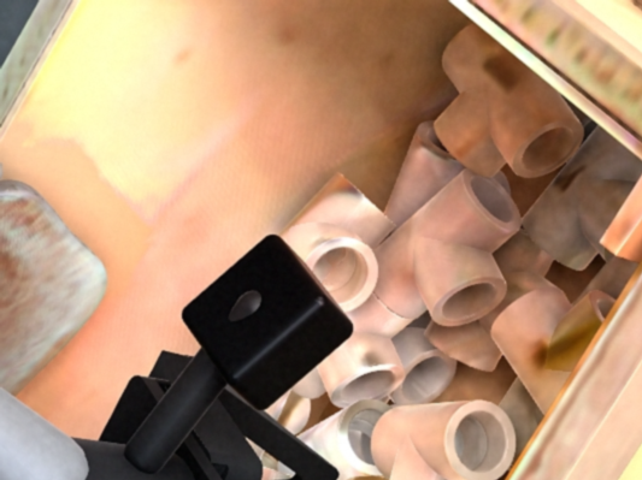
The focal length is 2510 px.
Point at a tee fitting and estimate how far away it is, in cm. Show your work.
Pixel: (466, 278)
Endpoints: (395, 313), (516, 205)
Apparent span = √((516 - 395)² + (313 - 205)²) = 162 px
Real span ≈ 6.7 cm
Depth = focal length × real span / apparent span = 2510 × 6.7 / 162 = 103.8 cm
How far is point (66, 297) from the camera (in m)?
0.984
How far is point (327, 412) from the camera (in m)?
1.129
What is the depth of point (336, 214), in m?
1.029
